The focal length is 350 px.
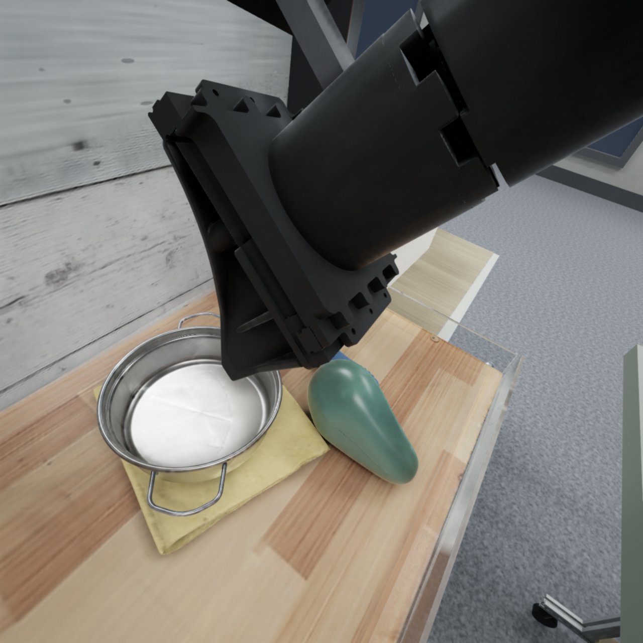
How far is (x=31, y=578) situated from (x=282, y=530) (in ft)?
0.384

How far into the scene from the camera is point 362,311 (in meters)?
0.139

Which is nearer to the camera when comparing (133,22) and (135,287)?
(133,22)

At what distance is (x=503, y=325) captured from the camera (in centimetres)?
133.7

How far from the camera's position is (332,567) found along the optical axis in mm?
184

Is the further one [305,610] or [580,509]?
[580,509]

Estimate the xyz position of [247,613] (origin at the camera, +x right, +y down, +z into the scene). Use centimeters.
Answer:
(-3.5, 13.8, 16.6)

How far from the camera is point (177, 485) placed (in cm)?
19.4

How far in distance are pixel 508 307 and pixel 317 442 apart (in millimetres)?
1434

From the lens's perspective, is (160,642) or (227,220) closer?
(227,220)

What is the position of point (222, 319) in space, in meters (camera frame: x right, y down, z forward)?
(-0.049, -0.001, 0.174)

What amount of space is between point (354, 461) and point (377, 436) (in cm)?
3.7

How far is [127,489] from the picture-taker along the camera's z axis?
19.5 centimetres

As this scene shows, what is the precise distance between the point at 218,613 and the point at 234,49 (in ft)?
1.037

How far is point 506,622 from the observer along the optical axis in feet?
2.213

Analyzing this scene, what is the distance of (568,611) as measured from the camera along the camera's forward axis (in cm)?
63.8

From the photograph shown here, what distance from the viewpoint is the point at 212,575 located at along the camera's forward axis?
6.86 inches
